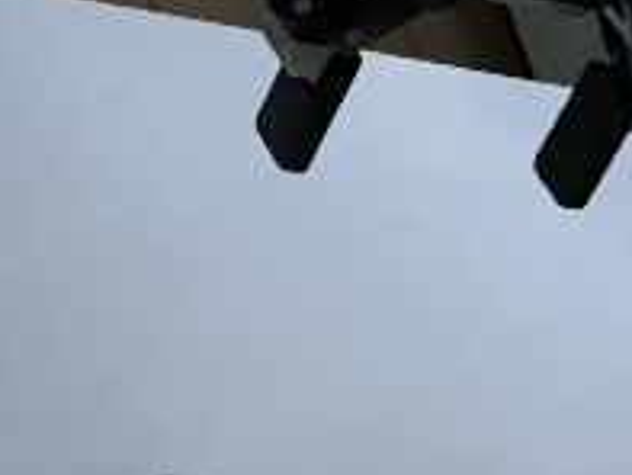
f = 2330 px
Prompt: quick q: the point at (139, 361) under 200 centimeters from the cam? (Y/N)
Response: Y.

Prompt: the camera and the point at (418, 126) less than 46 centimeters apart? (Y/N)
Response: N.

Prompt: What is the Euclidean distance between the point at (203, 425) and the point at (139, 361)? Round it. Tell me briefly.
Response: 4 centimeters

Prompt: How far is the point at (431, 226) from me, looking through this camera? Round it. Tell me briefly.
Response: About 108 centimeters.

